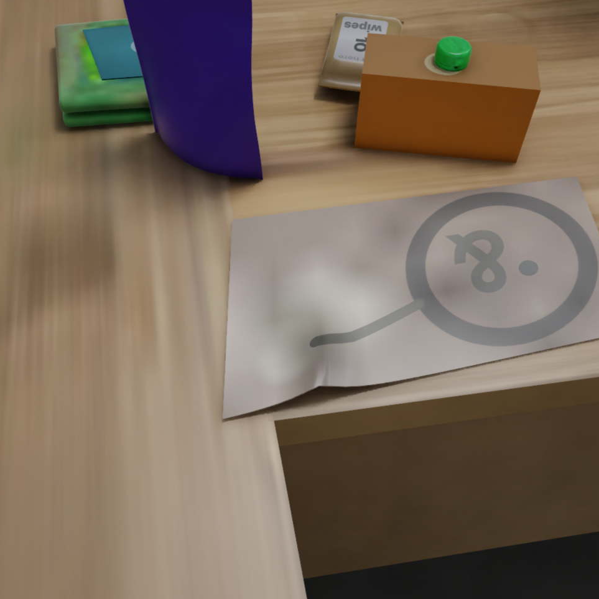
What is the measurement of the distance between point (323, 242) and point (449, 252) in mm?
102

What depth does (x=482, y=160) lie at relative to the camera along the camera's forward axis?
713mm

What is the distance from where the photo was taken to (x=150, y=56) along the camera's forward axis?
638 millimetres

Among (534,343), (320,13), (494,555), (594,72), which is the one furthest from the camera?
(494,555)

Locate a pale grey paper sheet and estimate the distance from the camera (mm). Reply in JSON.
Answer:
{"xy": [310, 281], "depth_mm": 607}

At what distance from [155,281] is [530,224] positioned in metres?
0.312

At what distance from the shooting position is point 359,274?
616mm

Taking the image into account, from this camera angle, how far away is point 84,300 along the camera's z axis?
0.592 metres

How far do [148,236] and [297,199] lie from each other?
13.0 cm

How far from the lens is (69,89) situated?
0.708m

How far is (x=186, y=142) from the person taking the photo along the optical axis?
2.219ft

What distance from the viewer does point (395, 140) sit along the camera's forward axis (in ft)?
2.320

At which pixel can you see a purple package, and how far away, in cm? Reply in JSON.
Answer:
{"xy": [209, 110], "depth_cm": 63.4}

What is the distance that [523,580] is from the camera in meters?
1.217

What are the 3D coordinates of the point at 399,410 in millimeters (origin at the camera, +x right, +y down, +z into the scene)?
(70, 78, 552)

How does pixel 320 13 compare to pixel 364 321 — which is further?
pixel 320 13

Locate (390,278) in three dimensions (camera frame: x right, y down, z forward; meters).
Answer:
(0.071, -0.016, 0.615)

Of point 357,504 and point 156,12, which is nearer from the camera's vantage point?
point 156,12

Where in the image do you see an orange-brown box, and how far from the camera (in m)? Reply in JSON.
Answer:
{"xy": [506, 84], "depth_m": 0.657}

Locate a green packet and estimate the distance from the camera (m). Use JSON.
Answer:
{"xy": [81, 95], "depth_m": 0.702}

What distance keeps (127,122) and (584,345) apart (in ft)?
1.448
